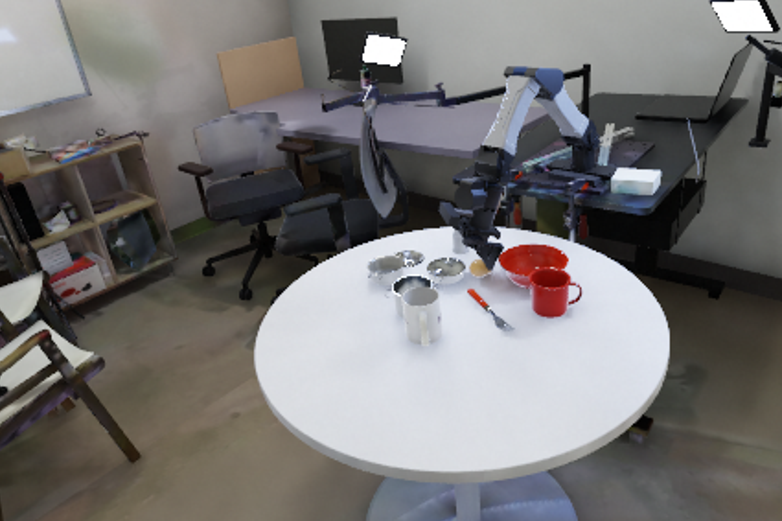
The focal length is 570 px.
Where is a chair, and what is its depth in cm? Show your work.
Pixel: (265, 201)
Edge pixels: (180, 164), (280, 217)
Apparent size = sqrt((280 - 180)^2 + (217 - 164)^2) = 113 px
Actual size: about 56.1 cm
Distance from the camera = focal length * actual size / apparent size = 570 * 56.1 / 113 = 283.0 cm
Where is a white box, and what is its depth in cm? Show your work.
Pixel: (626, 179)
Edge pixels: (611, 179), (660, 183)
Apparent size = sqrt((660 - 611)^2 + (183 - 179)^2) = 49 px
Actual size: about 12.5 cm
Distance from the camera = focal length * actual size / apparent size = 570 * 12.5 / 49 = 145.4 cm
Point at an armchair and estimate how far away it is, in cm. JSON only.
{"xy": [32, 370], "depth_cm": 192.0}
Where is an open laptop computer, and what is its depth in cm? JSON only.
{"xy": [687, 109], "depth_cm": 210.6}
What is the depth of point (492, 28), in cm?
287.0
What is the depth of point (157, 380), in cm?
239.6
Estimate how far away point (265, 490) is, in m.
1.815
